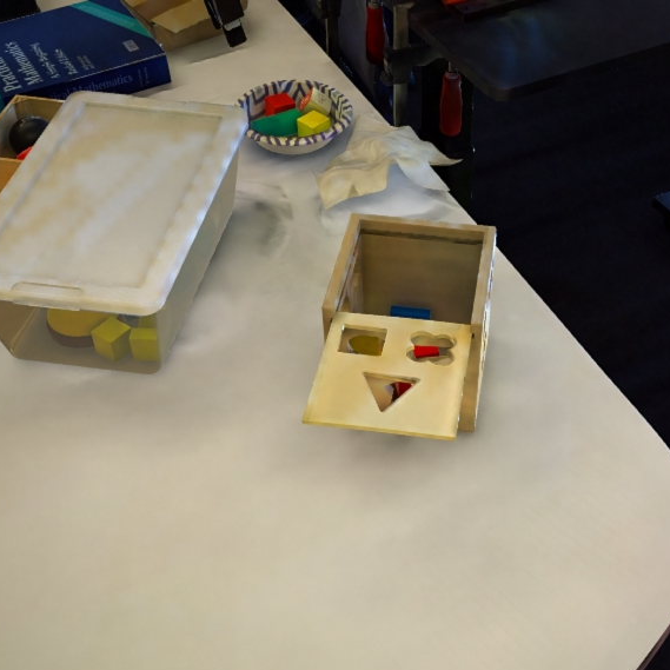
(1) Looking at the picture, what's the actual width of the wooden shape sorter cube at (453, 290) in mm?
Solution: Around 160 mm across.
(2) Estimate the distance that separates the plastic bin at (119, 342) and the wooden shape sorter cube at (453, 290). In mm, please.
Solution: Best guess: 328 mm.
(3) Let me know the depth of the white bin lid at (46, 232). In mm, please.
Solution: I'd say 1019 mm.
